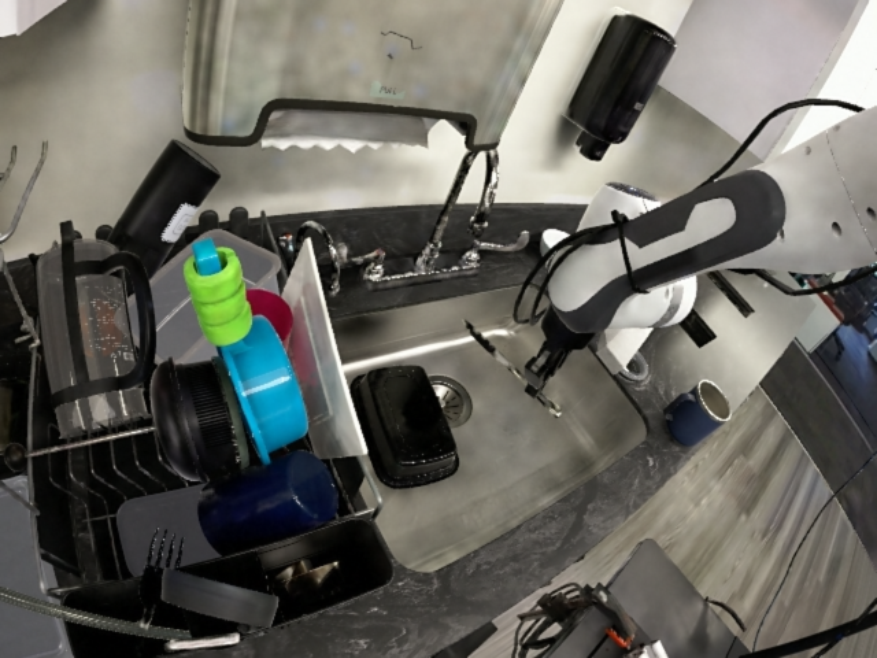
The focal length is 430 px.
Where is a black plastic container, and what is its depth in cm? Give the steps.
Location: (396, 425)
Edges: (384, 367), (424, 485)
Span in pixels = √((424 − 384)² + (485 − 367)²) = 125 px
Actual span ≈ 20.8 cm
Distance = focal length × actual span / span in pixels = 430 × 20.8 / 125 = 71.6 cm
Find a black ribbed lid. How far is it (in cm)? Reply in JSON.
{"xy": [202, 443], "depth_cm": 27.5}
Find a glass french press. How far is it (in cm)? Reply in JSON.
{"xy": [71, 302], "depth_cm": 28.7}
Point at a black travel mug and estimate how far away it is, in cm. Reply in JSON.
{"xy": [170, 176], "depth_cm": 37.2}
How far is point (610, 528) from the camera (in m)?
0.547
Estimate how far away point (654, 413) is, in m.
0.739
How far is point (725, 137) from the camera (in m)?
1.112
